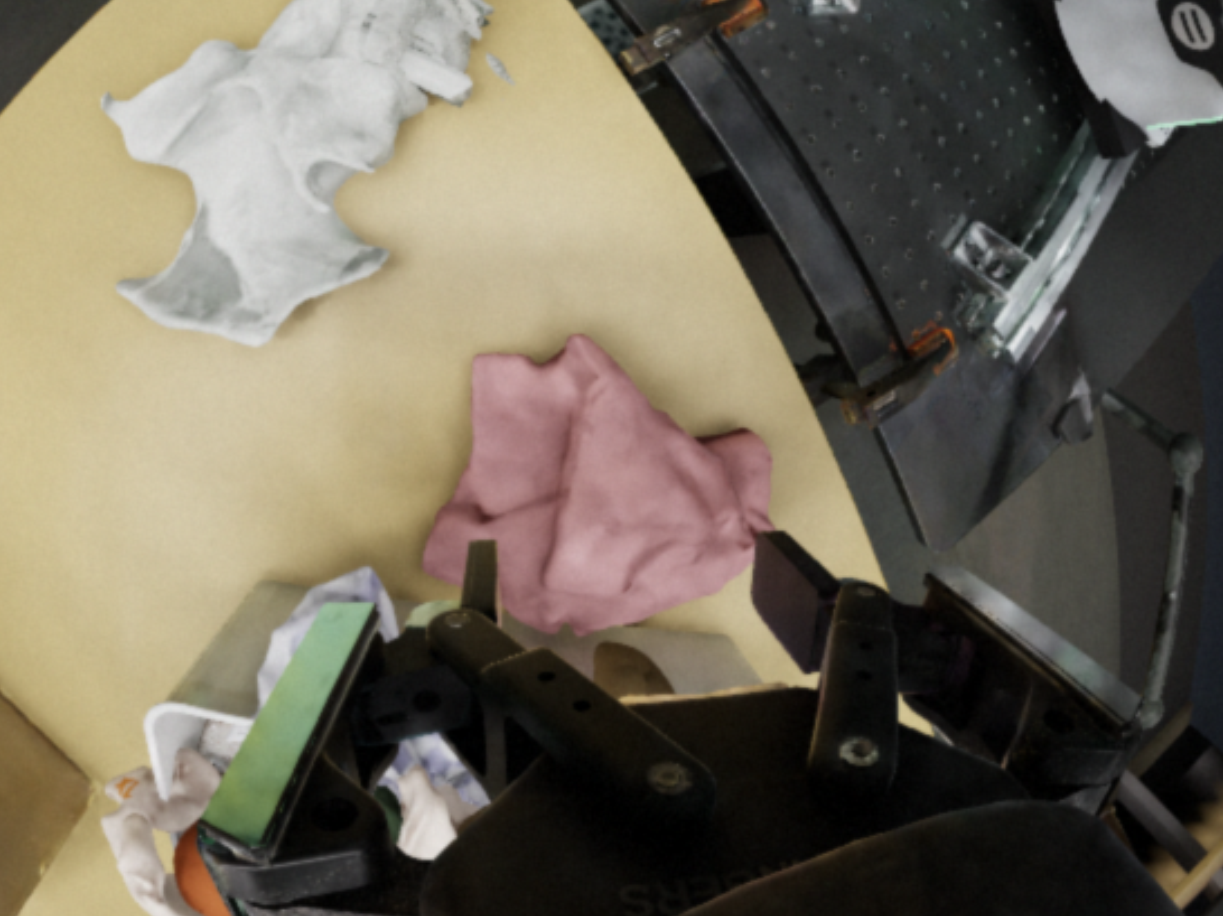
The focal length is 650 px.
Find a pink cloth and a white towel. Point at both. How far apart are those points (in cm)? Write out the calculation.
Pink cloth: at (664, 513), depth: about 34.0 cm
White towel: at (330, 119), depth: about 30.2 cm
Offset in the image plane: about 27.8 cm
Depth offset = 34.0 - 30.2 = 3.8 cm
Total distance = sqrt(offset in the image plane^2 + depth offset^2) = sqrt(27.8^2 + 3.8^2) = 28.1 cm
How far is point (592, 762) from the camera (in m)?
0.073
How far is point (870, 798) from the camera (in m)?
0.066
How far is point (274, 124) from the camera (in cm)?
30.5
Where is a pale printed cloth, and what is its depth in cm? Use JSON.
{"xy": [142, 867], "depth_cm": 23.5}
